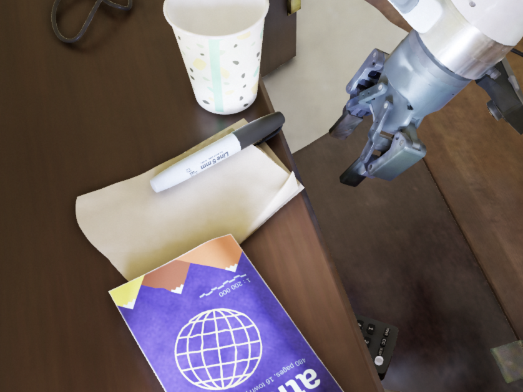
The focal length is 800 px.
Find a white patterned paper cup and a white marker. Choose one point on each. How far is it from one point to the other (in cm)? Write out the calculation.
White patterned paper cup: at (229, 58), depth ≈ 69.6 cm
White marker: at (193, 165), depth ≈ 69.7 cm
Difference across the image ≈ 9.8 cm
Depth difference = 69.7 - 69.6 = 0.1 cm
Distance = √(difference across the image² + depth difference²) = √(9.8² + 0.1²) = 9.8 cm
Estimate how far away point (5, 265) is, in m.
0.645
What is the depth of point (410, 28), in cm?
124.6
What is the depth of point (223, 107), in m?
0.751
